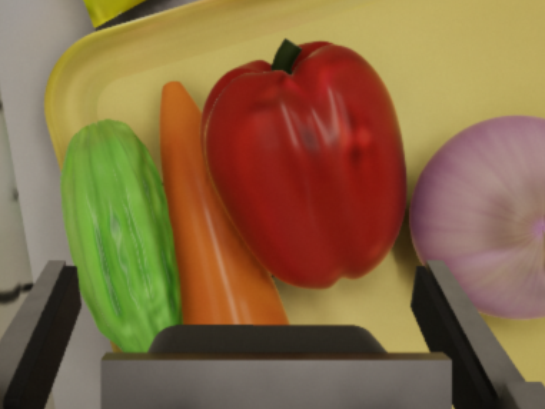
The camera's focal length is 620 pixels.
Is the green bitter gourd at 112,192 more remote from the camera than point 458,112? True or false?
false

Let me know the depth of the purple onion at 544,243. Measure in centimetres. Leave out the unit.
22.9

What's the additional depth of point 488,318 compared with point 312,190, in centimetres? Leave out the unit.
6.9

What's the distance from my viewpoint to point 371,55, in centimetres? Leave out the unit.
30.2

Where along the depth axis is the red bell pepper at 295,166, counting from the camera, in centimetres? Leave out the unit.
22.1

